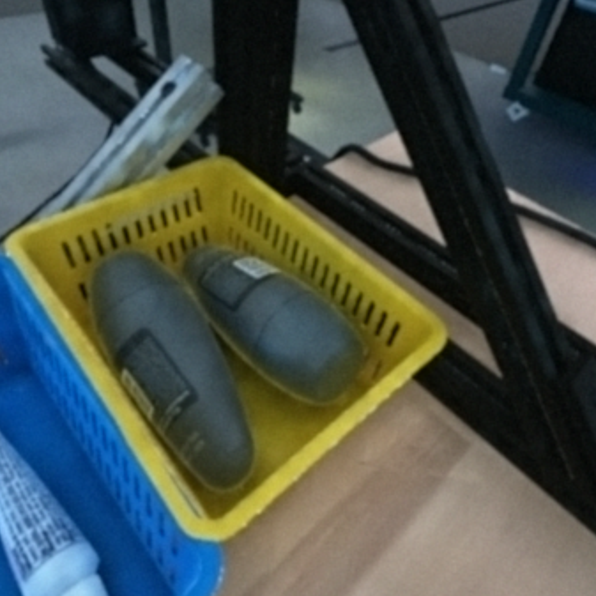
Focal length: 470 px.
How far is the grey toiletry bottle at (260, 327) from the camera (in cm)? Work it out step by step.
Physical size: about 4.2 cm
Edge pixels: (238, 353), (302, 282)
Apparent size = sqrt((302 - 238)^2 + (353 - 282)^2) = 96 px
Distance = focal length * physical size / apparent size = 470 * 4.2 / 96 = 20.6 cm
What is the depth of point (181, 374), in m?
0.18
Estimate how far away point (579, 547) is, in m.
0.18
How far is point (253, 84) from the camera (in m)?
0.22
